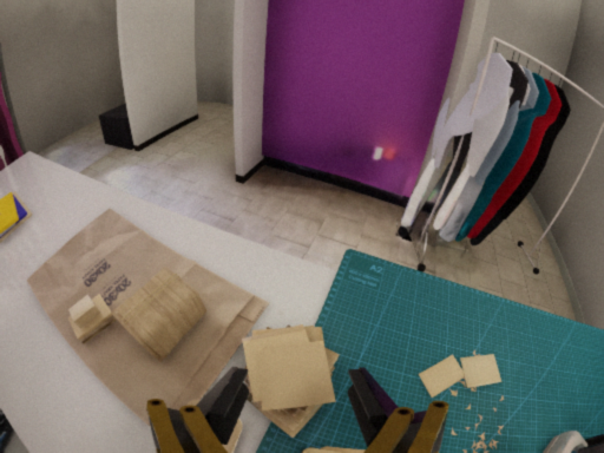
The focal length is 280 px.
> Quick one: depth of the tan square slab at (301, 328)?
24.9cm
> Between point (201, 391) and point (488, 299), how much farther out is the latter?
10.8cm
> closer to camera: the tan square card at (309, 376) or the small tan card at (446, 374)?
The tan square card
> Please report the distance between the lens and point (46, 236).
34.1cm
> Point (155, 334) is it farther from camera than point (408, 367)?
Nope
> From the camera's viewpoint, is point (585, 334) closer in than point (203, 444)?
Nope
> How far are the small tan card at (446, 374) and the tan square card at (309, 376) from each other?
16.3cm
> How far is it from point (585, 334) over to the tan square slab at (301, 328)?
49.7cm
